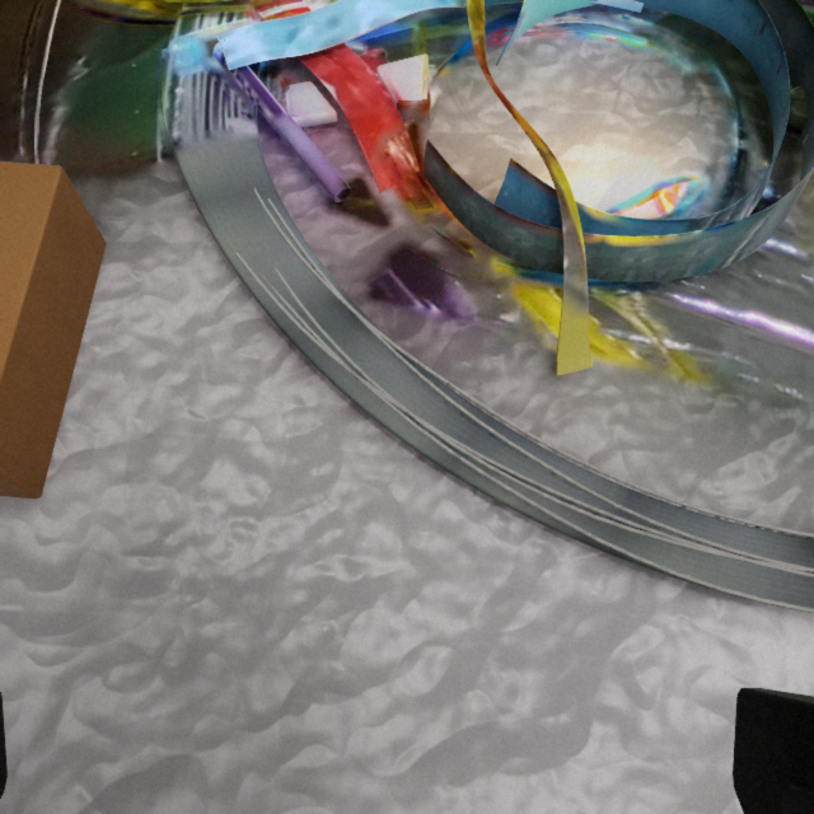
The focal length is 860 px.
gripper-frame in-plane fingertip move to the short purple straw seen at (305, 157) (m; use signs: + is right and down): [-0.025, -0.098]
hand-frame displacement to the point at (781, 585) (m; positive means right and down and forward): [0.096, 0.012, 0.092]
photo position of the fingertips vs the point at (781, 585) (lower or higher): lower
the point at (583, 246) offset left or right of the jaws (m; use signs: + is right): 0.051
